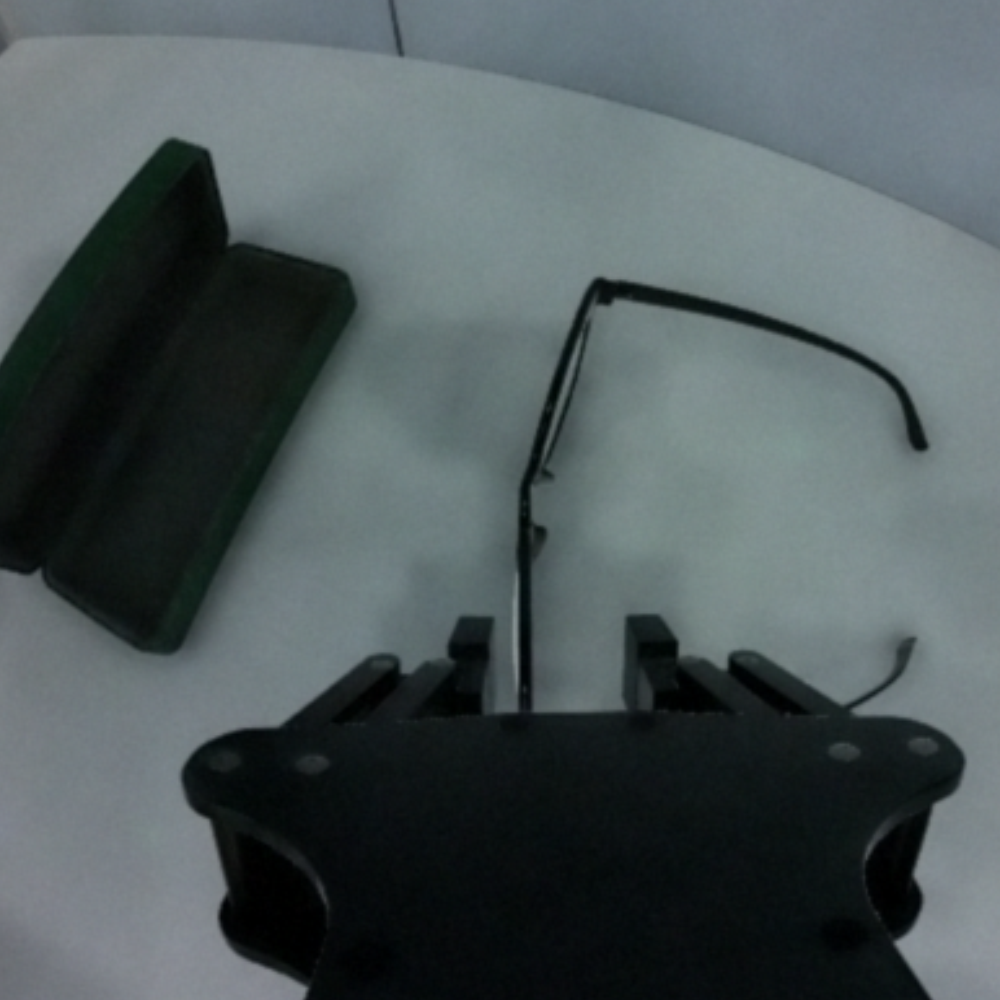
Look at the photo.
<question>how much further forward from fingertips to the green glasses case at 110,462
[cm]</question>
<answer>Approximately 9.1 cm.</answer>
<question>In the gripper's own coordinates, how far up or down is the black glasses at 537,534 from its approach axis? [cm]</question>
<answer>Up: 1.7 cm.</answer>
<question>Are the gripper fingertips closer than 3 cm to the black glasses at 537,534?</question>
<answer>No.</answer>
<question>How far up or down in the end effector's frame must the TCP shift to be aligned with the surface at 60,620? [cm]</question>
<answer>Down: 2.8 cm.</answer>
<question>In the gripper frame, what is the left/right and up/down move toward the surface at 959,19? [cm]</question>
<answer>Right: 16.8 cm and up: 21.3 cm.</answer>
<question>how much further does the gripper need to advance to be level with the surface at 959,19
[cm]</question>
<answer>Approximately 6.9 cm.</answer>
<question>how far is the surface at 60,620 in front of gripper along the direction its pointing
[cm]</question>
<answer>Approximately 7.5 cm.</answer>
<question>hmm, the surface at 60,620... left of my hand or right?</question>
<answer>Left.</answer>
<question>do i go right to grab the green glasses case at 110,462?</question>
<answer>No.</answer>
